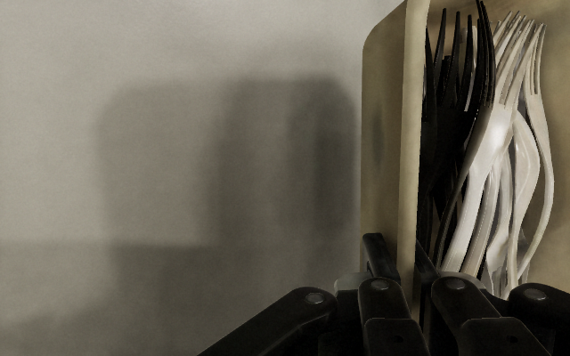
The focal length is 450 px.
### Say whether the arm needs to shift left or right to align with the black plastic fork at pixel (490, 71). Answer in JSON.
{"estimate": "right"}

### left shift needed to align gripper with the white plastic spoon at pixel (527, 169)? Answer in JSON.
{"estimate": false}

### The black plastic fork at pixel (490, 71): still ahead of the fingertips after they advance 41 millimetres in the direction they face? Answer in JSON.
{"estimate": false}

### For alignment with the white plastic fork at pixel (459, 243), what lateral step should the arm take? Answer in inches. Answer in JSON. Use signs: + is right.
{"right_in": 1.3}

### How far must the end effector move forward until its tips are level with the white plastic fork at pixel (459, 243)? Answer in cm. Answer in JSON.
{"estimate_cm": 2.0}

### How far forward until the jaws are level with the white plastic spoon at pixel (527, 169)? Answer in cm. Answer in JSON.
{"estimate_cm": 4.4}

